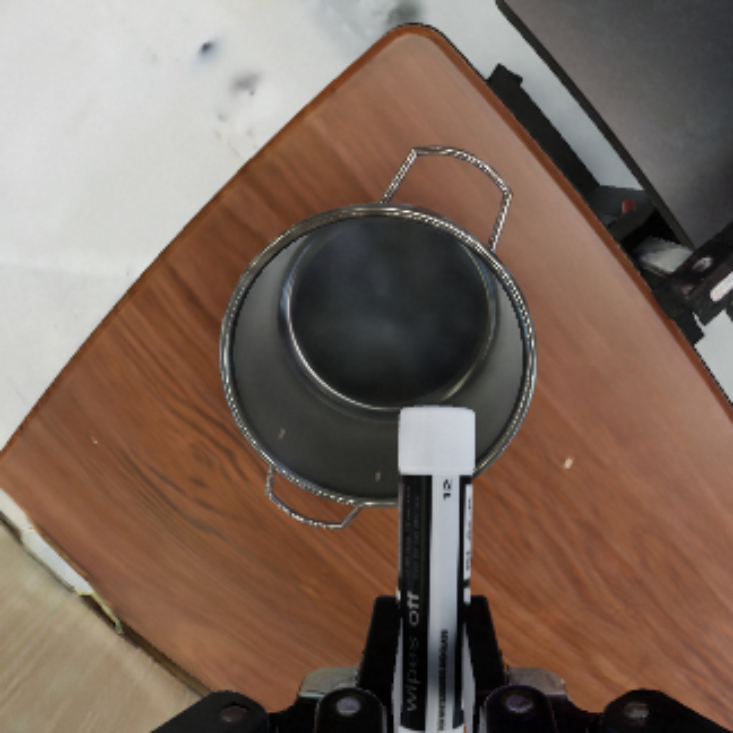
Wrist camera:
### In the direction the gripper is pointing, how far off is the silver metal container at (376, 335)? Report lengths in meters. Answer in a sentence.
Looking down the gripper's axis, the fingertips are behind the silver metal container at (376, 335) by 0.109 m.

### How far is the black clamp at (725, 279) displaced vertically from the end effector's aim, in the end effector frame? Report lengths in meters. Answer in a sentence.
Measured in the wrist cam image, the black clamp at (725, 279)'s vertical distance from the end effector's aim line is 0.083 m up.

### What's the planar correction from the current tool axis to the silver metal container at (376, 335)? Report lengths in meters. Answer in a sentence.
Pointing the fingers straight at the silver metal container at (376, 335) calls for a shift of 0.021 m to the left and 0.059 m up.

